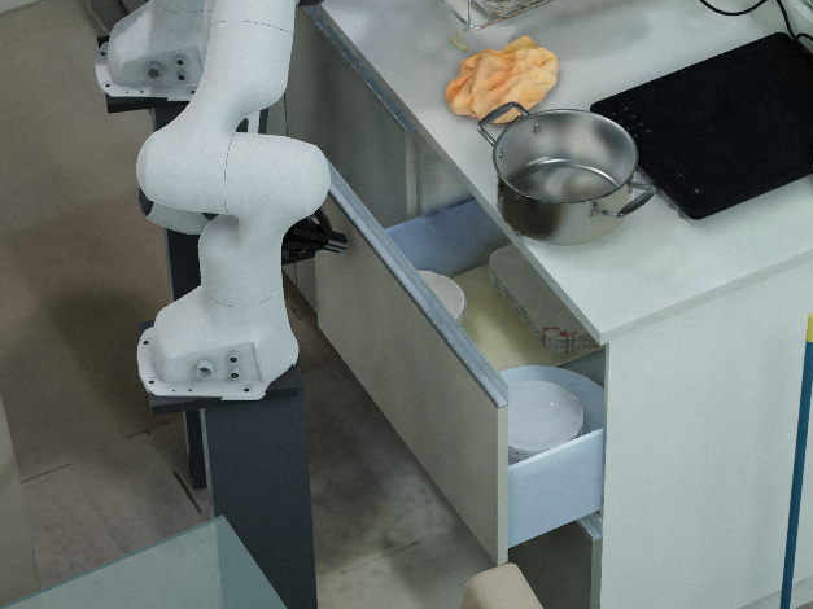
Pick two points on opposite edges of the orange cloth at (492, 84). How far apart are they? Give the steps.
Physical size ≈ 18.4 cm
Edge pixels: (447, 100), (557, 62)
Apparent size = √((557 − 447)² + (100 − 62)²) = 116 px
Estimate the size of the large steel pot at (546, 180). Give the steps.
Physical size ≈ 21.7 cm
Edge pixels: (495, 186), (637, 150)
Apparent size = √((637 − 495)² + (186 − 150)²) = 146 px
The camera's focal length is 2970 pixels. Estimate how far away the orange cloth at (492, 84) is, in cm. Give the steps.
Distance from the camera = focal length × physical size ÷ apparent size = 2970 × 18.4 ÷ 116 = 471.1 cm
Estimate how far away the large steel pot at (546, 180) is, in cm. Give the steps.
Distance from the camera = focal length × physical size ÷ apparent size = 2970 × 21.7 ÷ 146 = 441.4 cm
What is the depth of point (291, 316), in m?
5.503
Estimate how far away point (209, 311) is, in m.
4.050
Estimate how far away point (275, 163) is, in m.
3.878
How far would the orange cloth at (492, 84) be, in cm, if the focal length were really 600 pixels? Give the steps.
Distance from the camera = focal length × physical size ÷ apparent size = 600 × 18.4 ÷ 116 = 95.2 cm
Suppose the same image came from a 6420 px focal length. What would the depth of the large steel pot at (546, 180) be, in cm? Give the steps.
Distance from the camera = focal length × physical size ÷ apparent size = 6420 × 21.7 ÷ 146 = 954.2 cm
